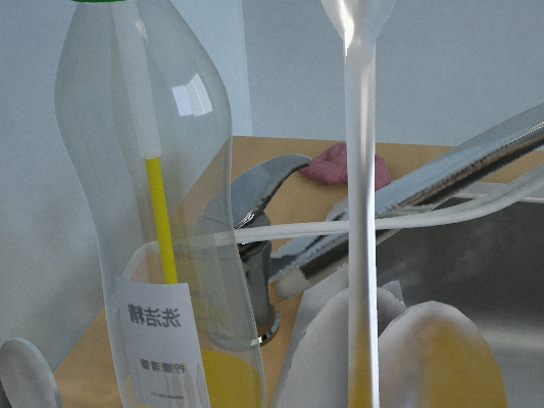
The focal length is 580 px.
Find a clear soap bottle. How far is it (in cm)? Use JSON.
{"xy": [150, 167], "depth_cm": 21.1}
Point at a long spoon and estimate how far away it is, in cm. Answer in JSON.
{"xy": [362, 23], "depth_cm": 8.0}
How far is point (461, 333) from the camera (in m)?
0.096
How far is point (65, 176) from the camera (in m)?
0.478
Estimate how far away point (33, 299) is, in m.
0.445
